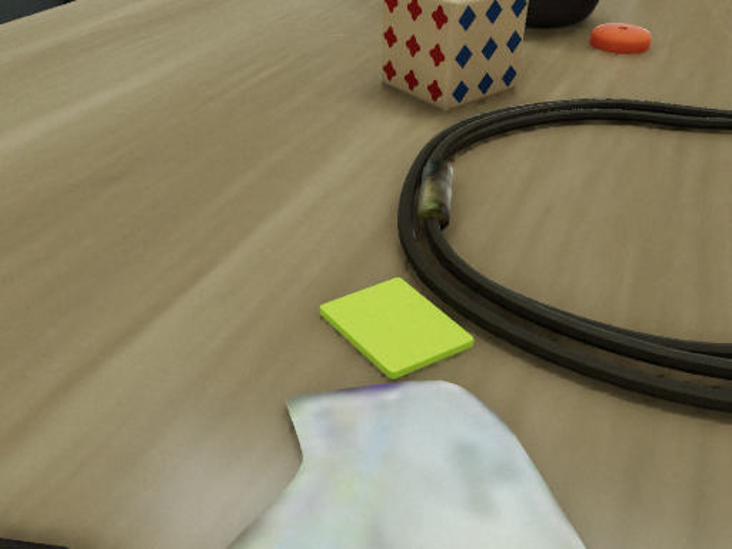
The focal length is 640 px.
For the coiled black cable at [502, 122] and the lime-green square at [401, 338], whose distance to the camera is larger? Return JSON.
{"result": "coiled black cable"}

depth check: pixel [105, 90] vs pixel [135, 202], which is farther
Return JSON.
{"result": "pixel [105, 90]"}

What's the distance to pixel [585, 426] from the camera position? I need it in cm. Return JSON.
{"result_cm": 17.3}

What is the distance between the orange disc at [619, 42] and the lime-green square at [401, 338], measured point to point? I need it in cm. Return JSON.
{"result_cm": 31.0}

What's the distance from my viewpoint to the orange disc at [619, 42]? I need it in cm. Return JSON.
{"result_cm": 40.8}

